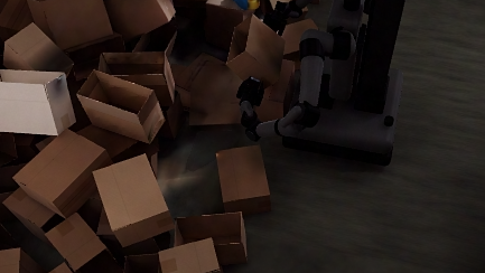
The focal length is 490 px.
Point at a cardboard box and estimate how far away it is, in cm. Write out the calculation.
Location: (27, 102)
Endpoints: (23, 132), (26, 70)
Size in the image = sqrt((26 - 23)^2 + (132 - 70)^2) = 62 px
Physical size: about 23.3 cm
Distance from the camera = focal length * physical size / size in the image = 490 * 23.3 / 62 = 184.1 cm
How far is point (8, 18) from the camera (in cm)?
196.4
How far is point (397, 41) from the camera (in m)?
2.621
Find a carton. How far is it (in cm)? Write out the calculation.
Location: (145, 201)
Endpoints: (118, 162), (147, 238)
Size in the image = sqrt((147 - 118)^2 + (238 - 162)^2) = 81 px
Physical size: about 28.6 cm
Distance from the camera = focal length * physical size / size in the image = 490 * 28.6 / 81 = 173.0 cm
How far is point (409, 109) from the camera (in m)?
2.385
